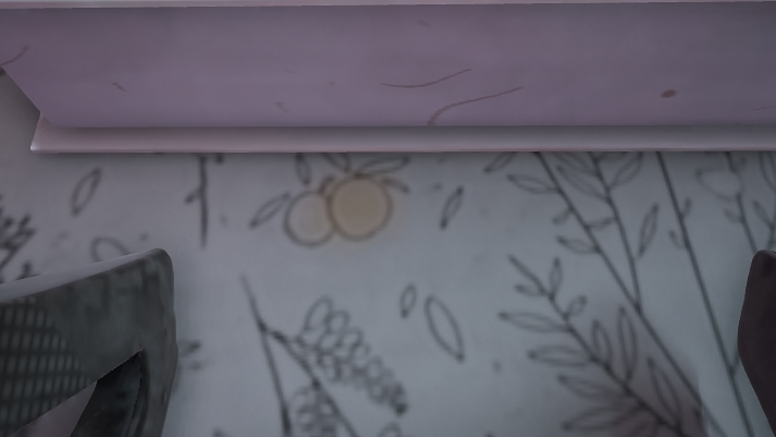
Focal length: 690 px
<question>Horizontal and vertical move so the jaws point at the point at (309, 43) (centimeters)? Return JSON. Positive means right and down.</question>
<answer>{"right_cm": -1.9, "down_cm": -2.9}</answer>
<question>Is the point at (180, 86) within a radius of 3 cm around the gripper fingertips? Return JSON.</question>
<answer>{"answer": false}</answer>
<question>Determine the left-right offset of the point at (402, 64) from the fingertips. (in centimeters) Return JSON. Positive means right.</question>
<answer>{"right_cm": -0.6}</answer>
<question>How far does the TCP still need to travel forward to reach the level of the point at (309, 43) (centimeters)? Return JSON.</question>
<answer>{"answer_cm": 1.5}</answer>
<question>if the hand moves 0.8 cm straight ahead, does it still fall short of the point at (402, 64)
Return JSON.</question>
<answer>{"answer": true}</answer>
